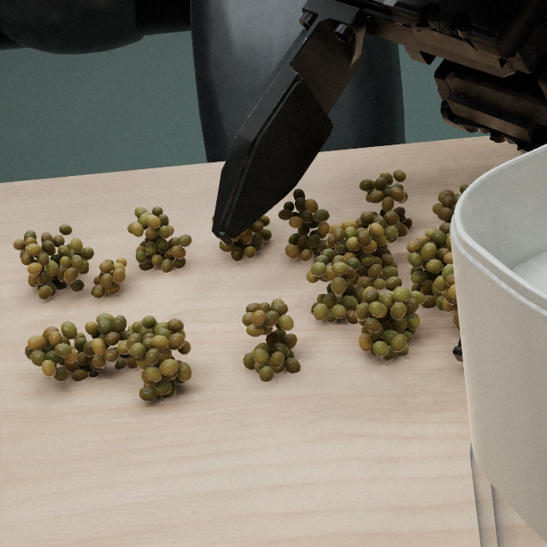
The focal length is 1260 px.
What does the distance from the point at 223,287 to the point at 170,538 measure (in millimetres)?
123

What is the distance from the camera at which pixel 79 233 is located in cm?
45.6

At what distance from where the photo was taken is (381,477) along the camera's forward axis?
0.294 meters

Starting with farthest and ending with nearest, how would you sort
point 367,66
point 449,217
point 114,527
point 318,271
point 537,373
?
point 367,66 > point 449,217 > point 318,271 > point 114,527 > point 537,373

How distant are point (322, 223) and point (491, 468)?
9.10 inches

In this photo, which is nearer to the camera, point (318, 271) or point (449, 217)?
point (318, 271)

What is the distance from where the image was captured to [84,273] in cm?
40.8

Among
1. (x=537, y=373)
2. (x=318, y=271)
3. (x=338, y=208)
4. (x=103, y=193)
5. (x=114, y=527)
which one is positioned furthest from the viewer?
(x=103, y=193)

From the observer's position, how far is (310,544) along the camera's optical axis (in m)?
0.277

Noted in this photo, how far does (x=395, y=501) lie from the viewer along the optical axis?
28.5 cm

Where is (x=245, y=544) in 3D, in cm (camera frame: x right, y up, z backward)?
(-0.6, -6.1, -28.1)

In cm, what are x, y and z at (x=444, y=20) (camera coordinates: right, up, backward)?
(4.6, 6.9, -34.0)

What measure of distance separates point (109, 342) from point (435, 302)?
0.307 feet

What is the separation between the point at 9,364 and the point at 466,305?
23.7cm

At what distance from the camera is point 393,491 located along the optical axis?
0.289 metres

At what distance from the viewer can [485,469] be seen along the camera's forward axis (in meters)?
0.174

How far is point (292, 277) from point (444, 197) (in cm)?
5.3

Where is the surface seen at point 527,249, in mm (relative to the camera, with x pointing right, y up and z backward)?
(38, 3, -186)

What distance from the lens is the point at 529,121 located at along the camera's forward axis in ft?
1.212

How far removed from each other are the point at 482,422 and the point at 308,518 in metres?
0.123

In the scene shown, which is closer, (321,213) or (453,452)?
(453,452)

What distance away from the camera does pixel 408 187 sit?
0.442 meters
